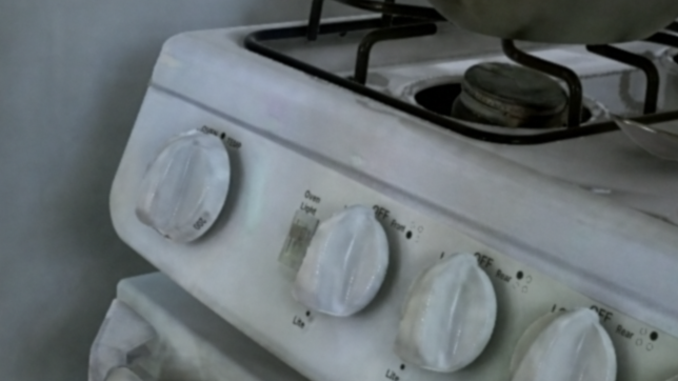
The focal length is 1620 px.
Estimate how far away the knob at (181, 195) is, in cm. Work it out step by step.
Actual size ~ 6.1 cm
Opposite edges: (167, 239), (203, 129)
Size in pixels = sqrt((203 - 167)**2 + (239 - 129)**2) = 116 px
Distance = focal length * actual size / size in pixels = 1620 * 6.1 / 116 = 85.2 cm
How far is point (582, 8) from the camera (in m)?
0.81
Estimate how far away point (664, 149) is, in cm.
74.3
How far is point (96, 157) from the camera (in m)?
1.03
